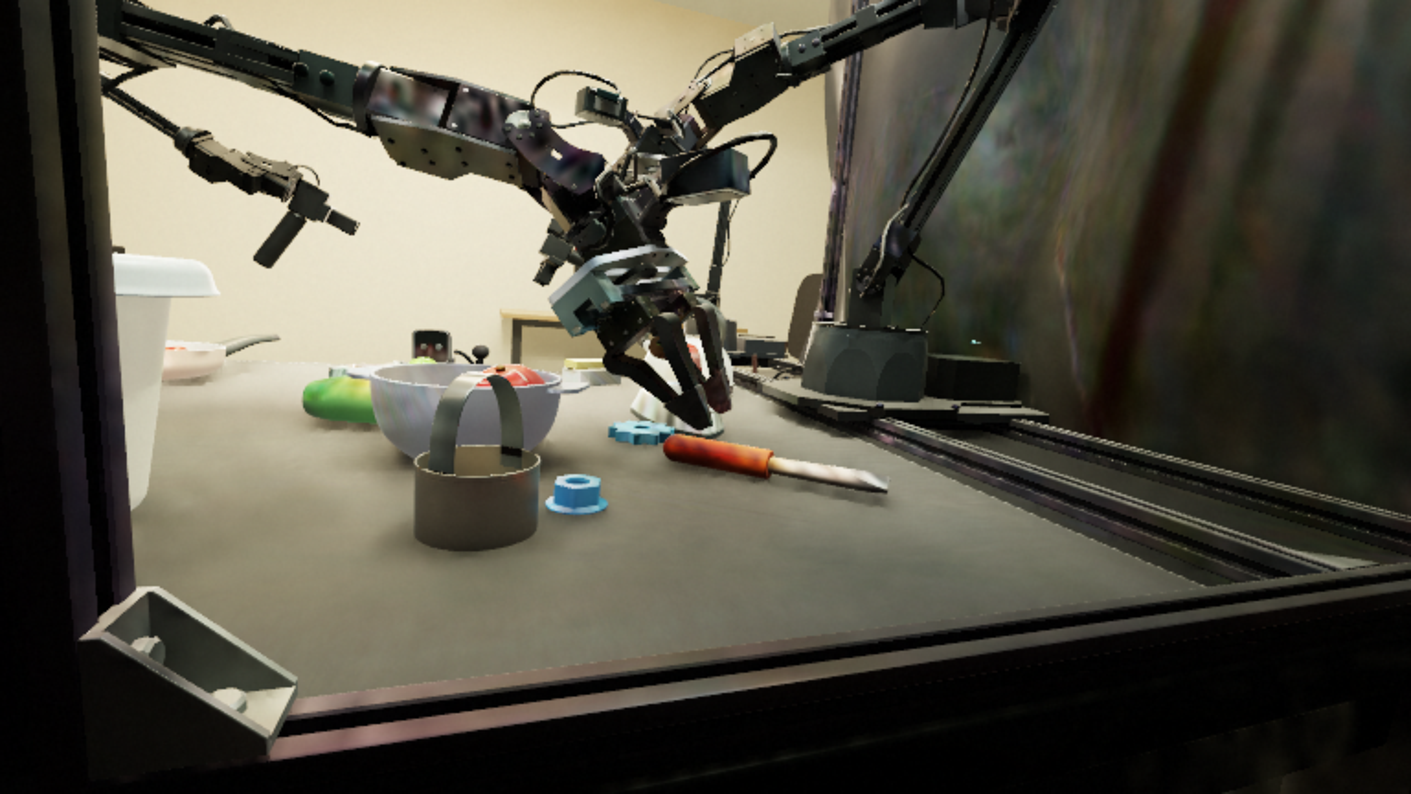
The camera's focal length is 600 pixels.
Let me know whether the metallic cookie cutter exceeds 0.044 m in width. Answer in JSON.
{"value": true}
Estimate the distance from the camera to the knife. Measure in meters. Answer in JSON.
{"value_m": 0.407}
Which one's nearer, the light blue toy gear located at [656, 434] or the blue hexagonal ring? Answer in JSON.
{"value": "blue hexagonal ring"}
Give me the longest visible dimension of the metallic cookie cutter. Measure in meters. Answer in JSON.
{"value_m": 0.079}
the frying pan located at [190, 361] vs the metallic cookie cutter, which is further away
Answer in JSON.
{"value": "frying pan"}
